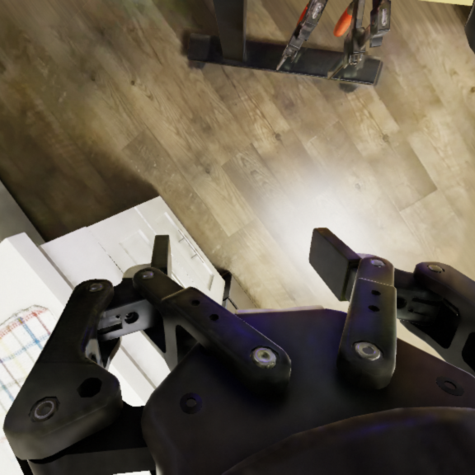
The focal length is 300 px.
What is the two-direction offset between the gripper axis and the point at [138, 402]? Shift it 107 mm left and 359 mm down.
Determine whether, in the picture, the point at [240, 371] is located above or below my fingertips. In the picture, the point at [240, 371] is below the fingertips.
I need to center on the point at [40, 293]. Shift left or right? Going by the photo, left.
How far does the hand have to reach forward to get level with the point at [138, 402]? About 165 mm.
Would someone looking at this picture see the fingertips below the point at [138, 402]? No.
